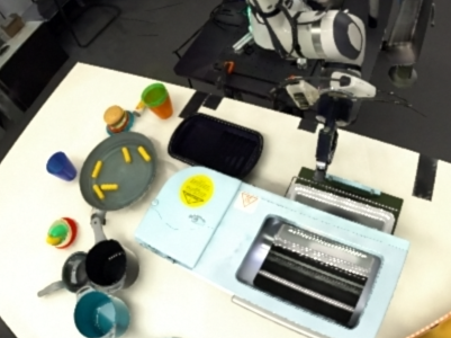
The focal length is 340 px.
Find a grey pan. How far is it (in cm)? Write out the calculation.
Position in the image: (129, 189)
Opposite edges: (87, 202), (150, 139)
Size in pixels = √((150 - 87)² + (202 - 139)²) = 89 px
Physical size ≈ 25.0 cm
Distance = focal length · physical size / size in pixels = 340 · 25.0 / 89 = 95.5 cm
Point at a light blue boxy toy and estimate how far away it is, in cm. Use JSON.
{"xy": [316, 304], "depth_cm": 56.2}
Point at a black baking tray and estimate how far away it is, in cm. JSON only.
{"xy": [197, 141], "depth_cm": 93.4}
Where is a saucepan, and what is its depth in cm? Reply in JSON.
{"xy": [114, 266], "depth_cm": 80.3}
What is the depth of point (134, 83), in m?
1.164
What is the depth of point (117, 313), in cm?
65.9
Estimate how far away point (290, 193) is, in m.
0.653
